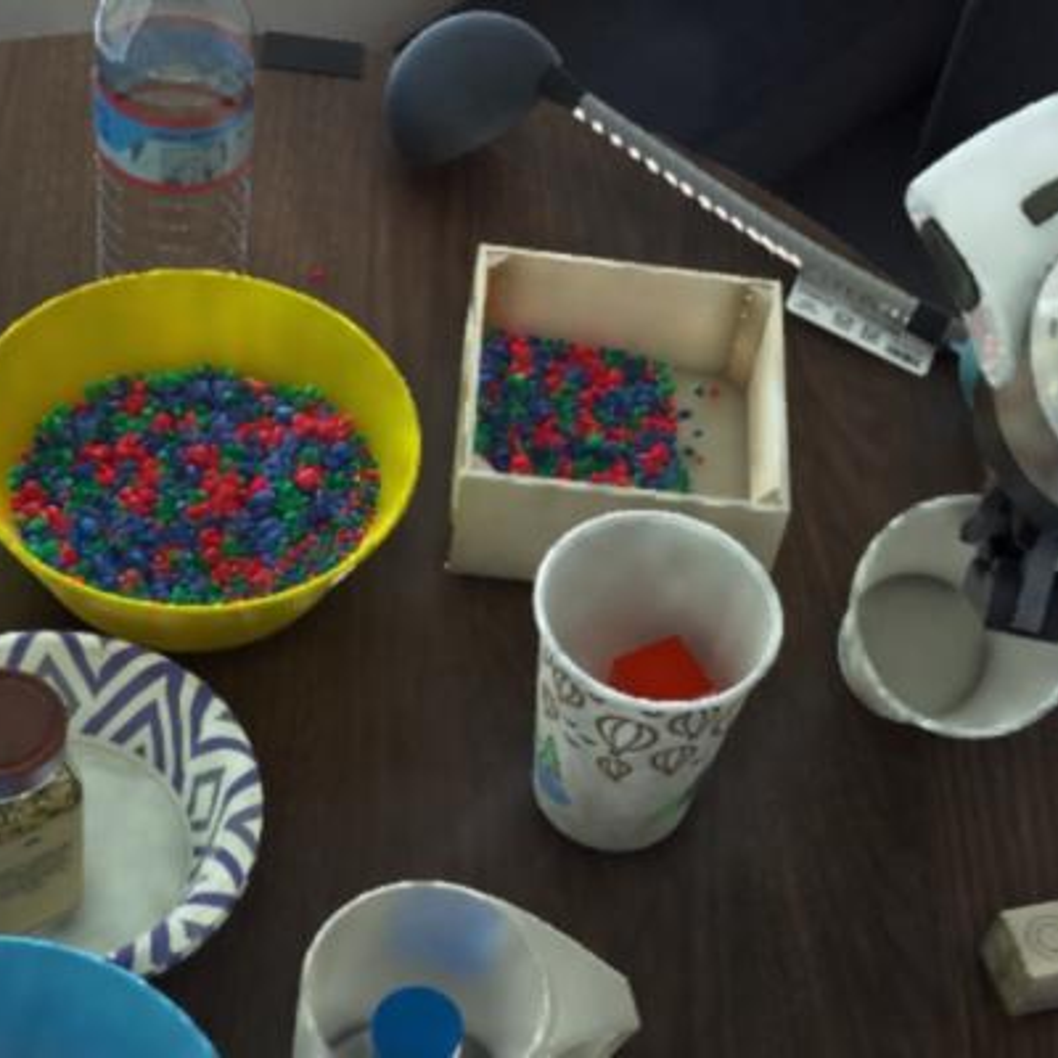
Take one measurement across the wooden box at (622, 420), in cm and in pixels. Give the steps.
Real span ≈ 13.4 cm
Edge pixels: (460, 408), (787, 434)
Span in pixels = sqrt((787 - 460)^2 + (434 - 408)^2) = 328 px
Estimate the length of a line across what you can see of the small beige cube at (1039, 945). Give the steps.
Real span ≈ 3.9 cm
Edge pixels: (1031, 907), (1052, 1007)
Span in pixels = sqrt((1052 - 1031)^2 + (1007 - 907)^2) = 102 px
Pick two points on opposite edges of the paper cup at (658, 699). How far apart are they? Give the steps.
Real span ≈ 12.9 cm
Edge pixels: (658, 511), (658, 840)
Span in pixels = 840 - 511 = 329 px
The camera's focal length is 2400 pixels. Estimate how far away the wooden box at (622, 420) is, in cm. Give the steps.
Depth = focal length * real span / span in pixels = 2400 * 13.4 / 328 = 98.0 cm
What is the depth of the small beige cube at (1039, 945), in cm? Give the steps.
Depth = focal length * real span / span in pixels = 2400 * 3.9 / 102 = 91.8 cm
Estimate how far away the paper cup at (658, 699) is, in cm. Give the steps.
Depth = focal length * real span / span in pixels = 2400 * 12.9 / 329 = 94.1 cm
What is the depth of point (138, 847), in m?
0.874
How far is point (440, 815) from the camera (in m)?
0.910
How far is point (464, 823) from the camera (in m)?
0.910
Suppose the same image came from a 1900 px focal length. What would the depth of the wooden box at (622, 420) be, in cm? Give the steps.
Depth = focal length * real span / span in pixels = 1900 * 13.4 / 328 = 77.6 cm
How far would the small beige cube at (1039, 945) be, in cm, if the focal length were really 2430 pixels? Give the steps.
Depth = focal length * real span / span in pixels = 2430 * 3.9 / 102 = 92.9 cm
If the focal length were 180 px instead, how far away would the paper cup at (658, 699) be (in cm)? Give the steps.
Depth = focal length * real span / span in pixels = 180 * 12.9 / 329 = 7.1 cm
